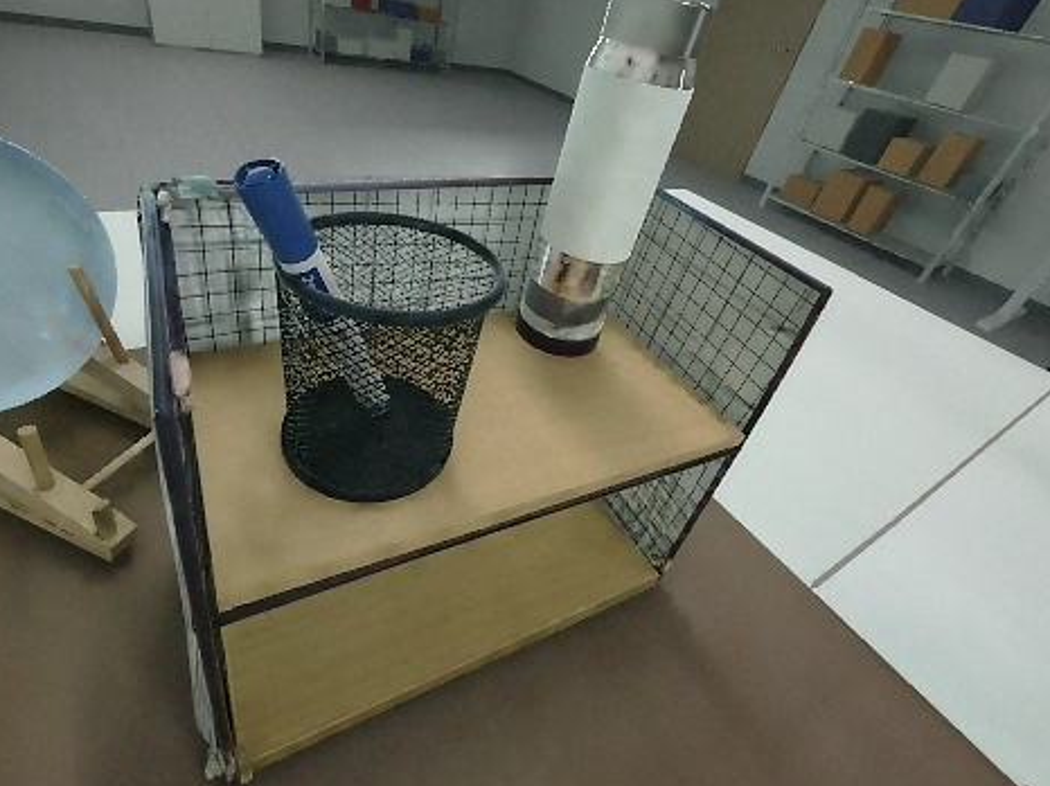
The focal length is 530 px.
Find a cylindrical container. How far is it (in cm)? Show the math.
Pixel: (607, 120)
Edges: (559, 159), (655, 186)
Size in pixels = √((655 − 559)² + (186 − 159)²) = 100 px
Real size ≈ 5.6 cm
Distance from the camera = focal length × real size ÷ size in pixels = 530 × 5.6 ÷ 100 = 29.7 cm
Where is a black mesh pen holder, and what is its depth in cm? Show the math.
Pixel: (406, 458)
Edges: (388, 212), (388, 501)
Size in pixels = 501 − 212 = 289 px
Real size ≈ 13.0 cm
Distance from the camera = focal length × real size ÷ size in pixels = 530 × 13.0 ÷ 289 = 23.8 cm
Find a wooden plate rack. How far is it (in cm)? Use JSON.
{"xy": [104, 530], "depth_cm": 32.7}
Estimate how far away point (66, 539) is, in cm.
34.4
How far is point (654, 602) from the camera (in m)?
0.393
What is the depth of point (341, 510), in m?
0.228
